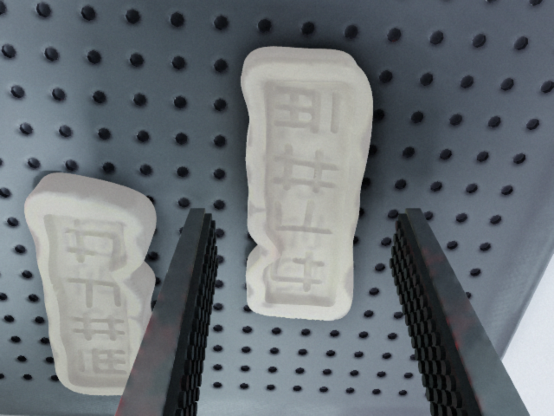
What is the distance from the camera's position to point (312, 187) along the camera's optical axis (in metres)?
0.173

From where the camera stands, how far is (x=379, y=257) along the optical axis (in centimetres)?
20.1

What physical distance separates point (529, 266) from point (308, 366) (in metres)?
0.105

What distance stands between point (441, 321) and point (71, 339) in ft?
0.523

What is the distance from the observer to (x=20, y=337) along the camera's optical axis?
0.227m

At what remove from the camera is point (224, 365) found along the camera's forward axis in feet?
0.777

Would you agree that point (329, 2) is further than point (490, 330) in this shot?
No

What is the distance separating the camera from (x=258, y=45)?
15.5cm

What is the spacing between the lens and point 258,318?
0.220 meters

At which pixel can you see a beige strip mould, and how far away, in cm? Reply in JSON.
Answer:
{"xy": [311, 210], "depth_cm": 18.0}

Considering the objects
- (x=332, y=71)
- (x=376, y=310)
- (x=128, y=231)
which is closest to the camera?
(x=332, y=71)

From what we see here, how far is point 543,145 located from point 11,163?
183mm

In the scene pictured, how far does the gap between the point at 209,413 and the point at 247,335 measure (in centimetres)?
6.1

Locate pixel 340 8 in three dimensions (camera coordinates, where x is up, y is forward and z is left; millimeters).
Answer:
(58, 149, -19)

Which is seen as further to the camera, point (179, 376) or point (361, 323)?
point (361, 323)

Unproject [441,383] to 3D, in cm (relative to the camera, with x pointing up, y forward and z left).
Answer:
(-3.7, 10.8, -3.5)

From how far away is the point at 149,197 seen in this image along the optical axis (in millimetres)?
187

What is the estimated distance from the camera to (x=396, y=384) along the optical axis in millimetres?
244
